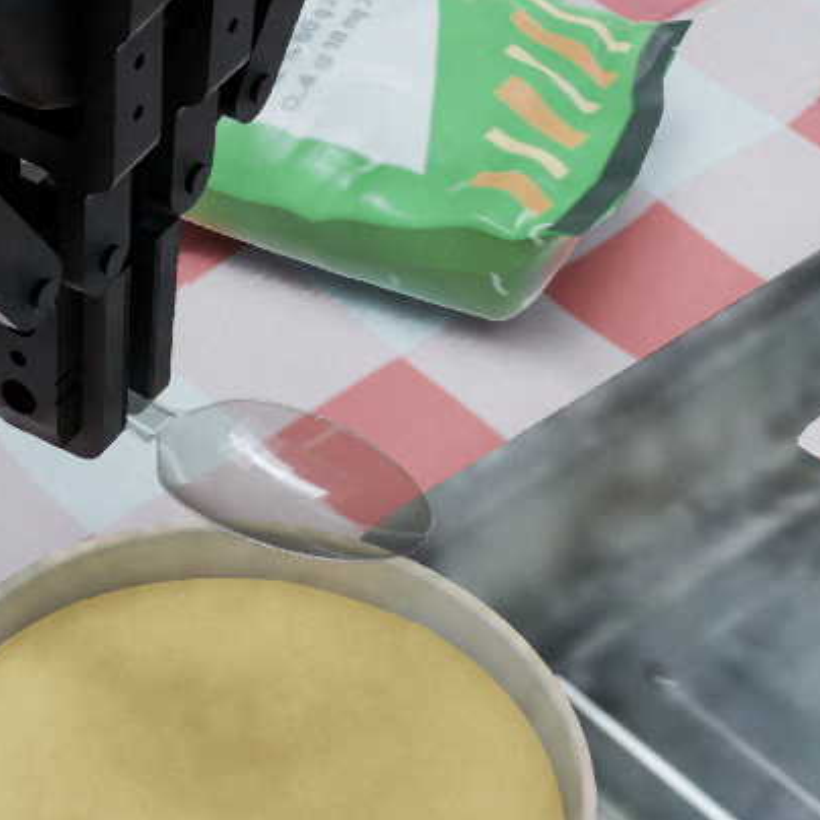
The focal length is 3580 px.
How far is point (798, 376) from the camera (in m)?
0.729
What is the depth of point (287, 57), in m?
0.739
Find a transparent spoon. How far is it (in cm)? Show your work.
Position in the image: (315, 484)
Endpoints: (156, 446), (431, 515)
Size in the image = √((431 - 156)² + (515 - 446)²) = 284 px
Real size ≈ 4.4 cm
Distance from the camera = focal length × real size / size in the image = 3580 × 4.4 / 284 = 55.5 cm
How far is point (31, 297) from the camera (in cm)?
50.6
